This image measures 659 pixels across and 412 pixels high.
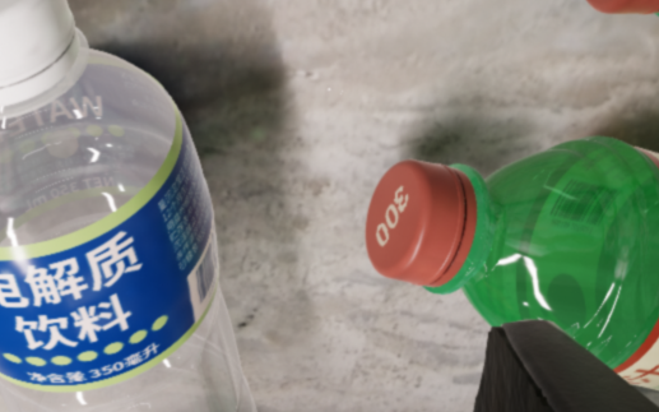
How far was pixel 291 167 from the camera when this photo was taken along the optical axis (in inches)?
11.86

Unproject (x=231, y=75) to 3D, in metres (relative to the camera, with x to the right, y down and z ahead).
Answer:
(-0.024, -0.032, 0.277)

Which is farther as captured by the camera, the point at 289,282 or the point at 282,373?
the point at 282,373

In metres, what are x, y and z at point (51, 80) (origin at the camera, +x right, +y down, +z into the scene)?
(-0.053, -0.024, 0.212)

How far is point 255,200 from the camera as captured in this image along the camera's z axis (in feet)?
1.004

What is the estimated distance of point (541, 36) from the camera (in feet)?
0.959

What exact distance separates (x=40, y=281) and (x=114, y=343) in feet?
0.081

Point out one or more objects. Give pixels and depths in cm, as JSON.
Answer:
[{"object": "clear plastic bottle", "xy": [87, 301], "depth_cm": 22.5}]

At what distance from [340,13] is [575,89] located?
0.236 ft

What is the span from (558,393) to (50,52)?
152 millimetres

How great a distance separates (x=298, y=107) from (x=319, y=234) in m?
0.045

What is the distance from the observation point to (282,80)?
0.925 feet

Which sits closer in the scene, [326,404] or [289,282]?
[289,282]

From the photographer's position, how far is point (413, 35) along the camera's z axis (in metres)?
0.282

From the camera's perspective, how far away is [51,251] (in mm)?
216

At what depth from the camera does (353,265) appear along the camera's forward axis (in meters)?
0.331

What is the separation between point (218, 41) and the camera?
270mm

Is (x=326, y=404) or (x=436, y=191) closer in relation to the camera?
(x=436, y=191)
